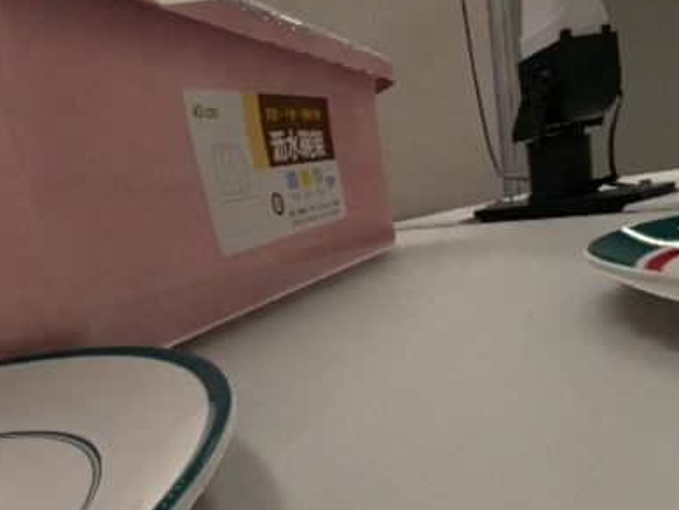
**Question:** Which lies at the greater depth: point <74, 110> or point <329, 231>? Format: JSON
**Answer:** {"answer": "point <329, 231>"}

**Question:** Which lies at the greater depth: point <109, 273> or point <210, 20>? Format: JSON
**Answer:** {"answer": "point <210, 20>"}

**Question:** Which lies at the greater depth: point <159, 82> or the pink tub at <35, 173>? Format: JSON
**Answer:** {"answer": "point <159, 82>"}

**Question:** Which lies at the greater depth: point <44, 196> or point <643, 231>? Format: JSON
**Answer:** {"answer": "point <643, 231>"}

